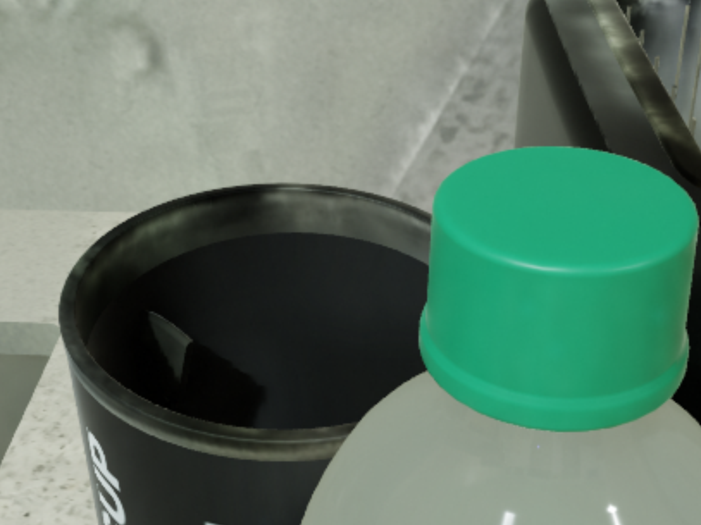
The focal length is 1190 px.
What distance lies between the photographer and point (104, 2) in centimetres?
60.0

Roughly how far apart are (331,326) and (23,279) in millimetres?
310

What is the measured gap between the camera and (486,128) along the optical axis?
2.049ft

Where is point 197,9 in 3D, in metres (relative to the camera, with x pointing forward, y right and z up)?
(0.599, -0.078, 0.129)

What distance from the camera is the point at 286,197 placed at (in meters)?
0.33

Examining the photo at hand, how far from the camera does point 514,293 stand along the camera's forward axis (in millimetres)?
156

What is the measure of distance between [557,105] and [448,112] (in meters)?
0.27

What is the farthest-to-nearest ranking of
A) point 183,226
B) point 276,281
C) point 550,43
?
point 550,43 > point 276,281 > point 183,226

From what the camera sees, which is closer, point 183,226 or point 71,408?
point 183,226

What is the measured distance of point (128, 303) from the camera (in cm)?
31.3

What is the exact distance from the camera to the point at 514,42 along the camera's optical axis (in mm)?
598

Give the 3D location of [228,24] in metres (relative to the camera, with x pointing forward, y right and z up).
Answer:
(0.602, -0.062, 0.121)

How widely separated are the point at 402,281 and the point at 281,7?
0.996ft

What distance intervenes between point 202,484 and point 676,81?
260 mm

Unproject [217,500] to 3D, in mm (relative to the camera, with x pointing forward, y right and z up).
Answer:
(245, -27, -49)

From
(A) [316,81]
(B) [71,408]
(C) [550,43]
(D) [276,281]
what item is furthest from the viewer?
(A) [316,81]

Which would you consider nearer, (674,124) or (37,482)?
(674,124)

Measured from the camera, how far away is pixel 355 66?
61.0 centimetres

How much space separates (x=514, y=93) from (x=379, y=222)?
31.1cm

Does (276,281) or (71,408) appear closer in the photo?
(276,281)

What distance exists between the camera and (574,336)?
0.16 m

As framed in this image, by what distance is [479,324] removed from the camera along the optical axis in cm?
16.1

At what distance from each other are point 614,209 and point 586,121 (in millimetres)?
174
